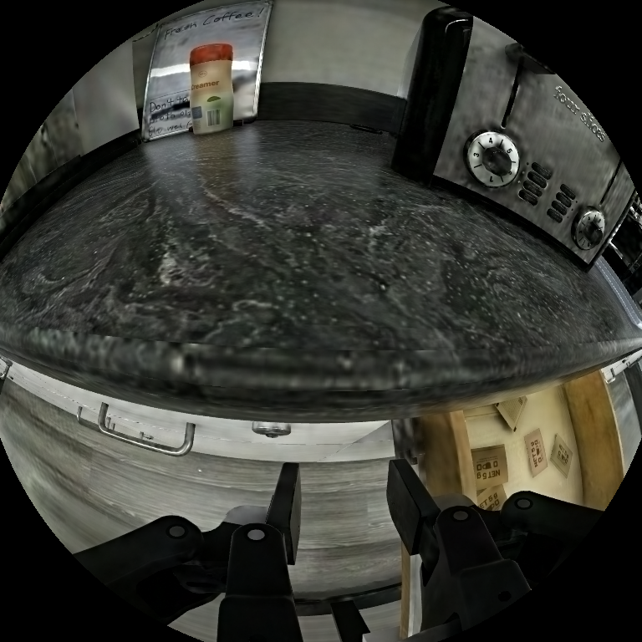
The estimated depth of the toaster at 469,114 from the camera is four inches.
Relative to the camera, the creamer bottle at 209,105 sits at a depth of nine inches.
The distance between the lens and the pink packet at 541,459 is six inches.
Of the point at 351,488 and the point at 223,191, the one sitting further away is the point at 351,488.
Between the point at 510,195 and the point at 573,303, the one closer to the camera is the point at 573,303.
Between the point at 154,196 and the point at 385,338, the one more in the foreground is the point at 385,338.
